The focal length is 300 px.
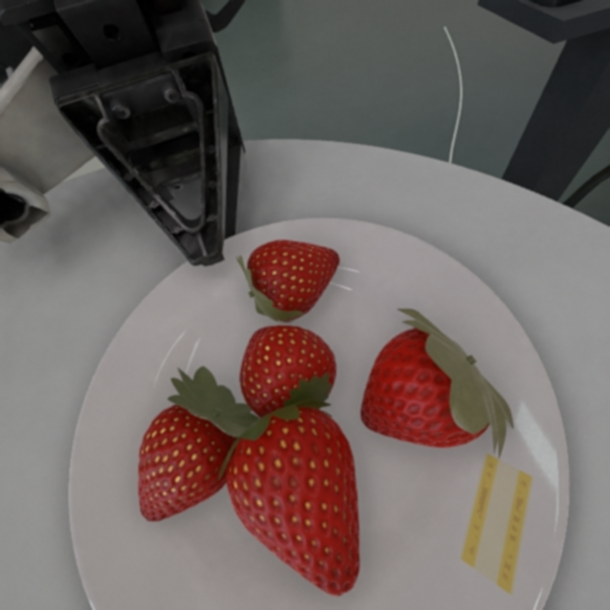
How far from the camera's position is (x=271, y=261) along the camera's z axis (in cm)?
10.4

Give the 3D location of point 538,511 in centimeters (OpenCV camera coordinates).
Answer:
(5.9, 5.2, 7.6)

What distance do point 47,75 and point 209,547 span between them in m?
0.190

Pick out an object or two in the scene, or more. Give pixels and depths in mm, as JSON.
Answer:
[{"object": "red strawberry", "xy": [408, 407], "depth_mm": 76}]

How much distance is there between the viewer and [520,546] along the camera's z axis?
0.073 metres

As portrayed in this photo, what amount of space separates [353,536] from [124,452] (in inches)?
3.06

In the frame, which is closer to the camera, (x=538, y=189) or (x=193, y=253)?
(x=193, y=253)

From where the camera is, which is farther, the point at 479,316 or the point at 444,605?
the point at 479,316

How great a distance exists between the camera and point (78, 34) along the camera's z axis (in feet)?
0.341

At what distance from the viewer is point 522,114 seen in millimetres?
1287

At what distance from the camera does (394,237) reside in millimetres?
128

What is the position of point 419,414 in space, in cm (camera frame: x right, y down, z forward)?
(2.9, 2.7, 7.5)

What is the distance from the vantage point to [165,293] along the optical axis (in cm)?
13.1

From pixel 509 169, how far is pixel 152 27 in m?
0.419

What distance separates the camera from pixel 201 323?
0.416 ft

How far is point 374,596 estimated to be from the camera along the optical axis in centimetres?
7.4

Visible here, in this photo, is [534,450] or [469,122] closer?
[534,450]
